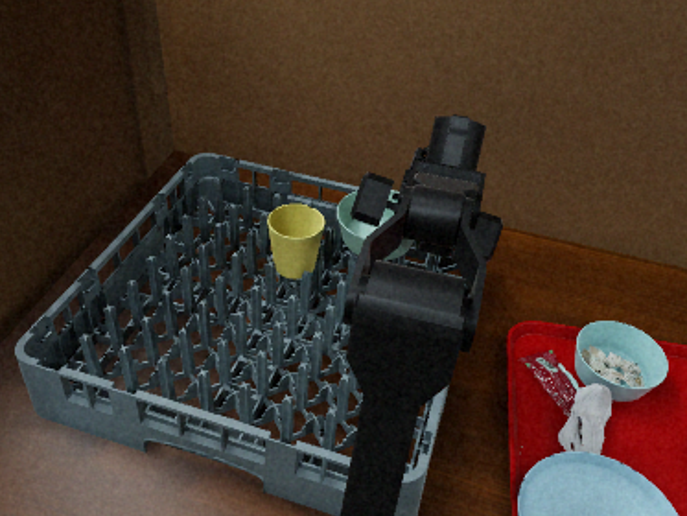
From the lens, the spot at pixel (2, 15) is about 76.0 centimetres away.
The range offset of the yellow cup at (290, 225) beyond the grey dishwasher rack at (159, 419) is 18.8 centimetres.
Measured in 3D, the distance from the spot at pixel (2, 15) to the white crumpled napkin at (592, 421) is 86.4 centimetres.
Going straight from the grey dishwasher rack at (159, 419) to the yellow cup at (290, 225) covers 32.5 centimetres.
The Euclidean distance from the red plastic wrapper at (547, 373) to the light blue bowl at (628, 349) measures 13.7 centimetres.
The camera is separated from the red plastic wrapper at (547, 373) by 86.8 centimetres.
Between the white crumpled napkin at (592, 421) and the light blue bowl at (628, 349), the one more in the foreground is the white crumpled napkin.
